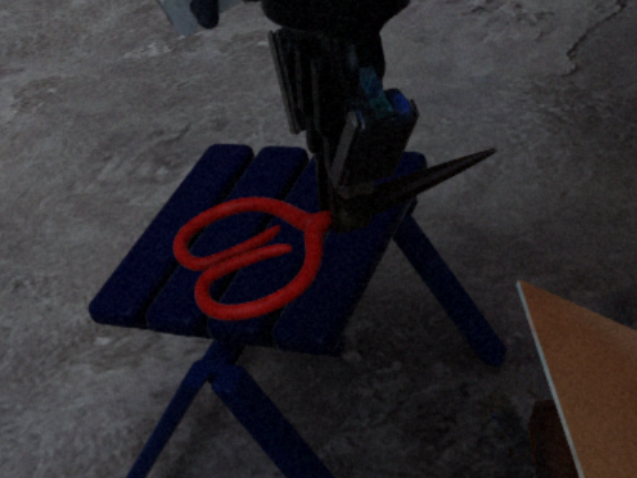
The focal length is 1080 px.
[INFO] range the blue stool near (297, 327) to the red handled scissors near (236, 255) (centimeters): 14.8
[INFO] camera-to-blue stool near (297, 327) distance (centimeters): 74.7
[INFO] measured depth of the red handled scissors near (236, 255) (centimeters): 61.2
[INFO] point (454, 340) depth value (centimeters): 107.2
